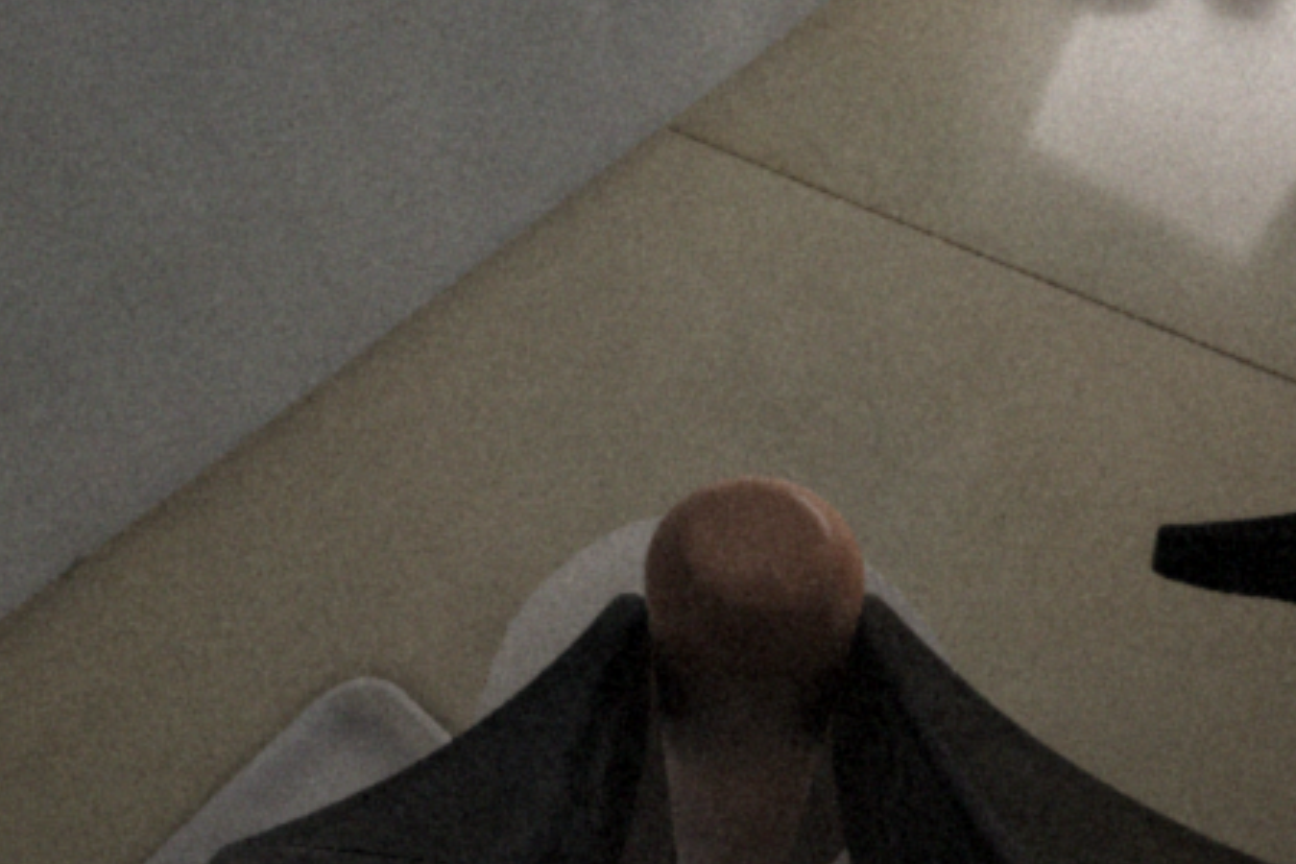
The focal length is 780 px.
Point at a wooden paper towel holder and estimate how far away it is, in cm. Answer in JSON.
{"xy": [773, 617], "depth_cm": 8.1}
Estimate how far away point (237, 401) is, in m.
0.516
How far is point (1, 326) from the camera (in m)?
0.385
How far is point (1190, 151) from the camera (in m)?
0.768
